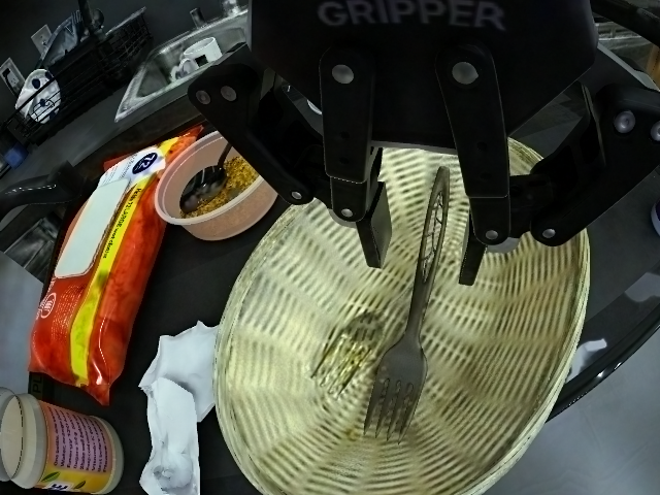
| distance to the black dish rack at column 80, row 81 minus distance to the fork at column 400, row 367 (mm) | 340 |
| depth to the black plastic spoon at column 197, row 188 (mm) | 276 |
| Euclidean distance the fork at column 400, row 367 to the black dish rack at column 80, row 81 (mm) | 802 |
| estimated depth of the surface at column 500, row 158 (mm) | 65 |
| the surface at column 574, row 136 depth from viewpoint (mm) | 74 |
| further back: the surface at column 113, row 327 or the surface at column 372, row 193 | surface at column 113, row 327 |
